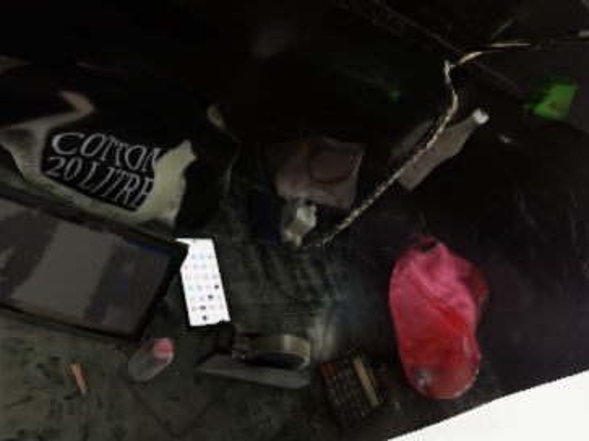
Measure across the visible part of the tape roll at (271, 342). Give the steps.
Physical span ≈ 9.4 cm
Edges: (250, 342), (309, 353)
Apparent span = sqrt((309 - 250)^2 + (353 - 342)^2) = 60 px
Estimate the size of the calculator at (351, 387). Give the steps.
Physical span ≈ 12.7 cm
Edges: (337, 355), (366, 419)
Apparent span = sqrt((366 - 337)^2 + (419 - 355)^2) = 70 px
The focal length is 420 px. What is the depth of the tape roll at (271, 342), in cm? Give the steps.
Distance from the camera = focal length * physical span / apparent span = 420 * 9.4 / 60 = 65.8 cm
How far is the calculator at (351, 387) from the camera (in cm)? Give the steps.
Distance from the camera = focal length * physical span / apparent span = 420 * 12.7 / 70 = 76.2 cm
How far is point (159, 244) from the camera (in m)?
0.587
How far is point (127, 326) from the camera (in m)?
0.611
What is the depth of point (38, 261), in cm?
54.6
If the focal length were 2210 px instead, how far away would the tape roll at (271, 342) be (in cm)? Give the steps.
Distance from the camera = focal length * physical span / apparent span = 2210 * 9.4 / 60 = 346.2 cm
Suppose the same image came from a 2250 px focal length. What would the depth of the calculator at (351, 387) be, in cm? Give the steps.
Distance from the camera = focal length * physical span / apparent span = 2250 * 12.7 / 70 = 408.2 cm
